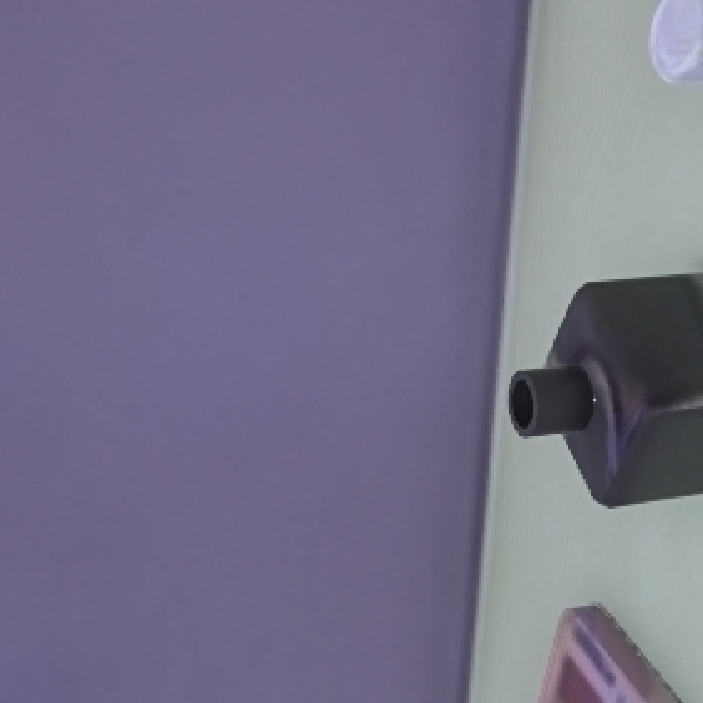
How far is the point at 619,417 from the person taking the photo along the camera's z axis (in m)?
0.251

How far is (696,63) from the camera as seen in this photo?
0.763 feet

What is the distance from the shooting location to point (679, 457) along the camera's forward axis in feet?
0.838

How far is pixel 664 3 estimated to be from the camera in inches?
9.48

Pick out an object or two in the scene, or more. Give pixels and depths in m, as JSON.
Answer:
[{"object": "dark nail polish bottle", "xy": [671, 367], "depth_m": 0.252}]

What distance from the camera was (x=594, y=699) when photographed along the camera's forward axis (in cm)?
30.9

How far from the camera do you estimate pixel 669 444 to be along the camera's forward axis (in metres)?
0.251

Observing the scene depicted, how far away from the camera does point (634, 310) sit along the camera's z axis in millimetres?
260

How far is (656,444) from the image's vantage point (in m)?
0.250
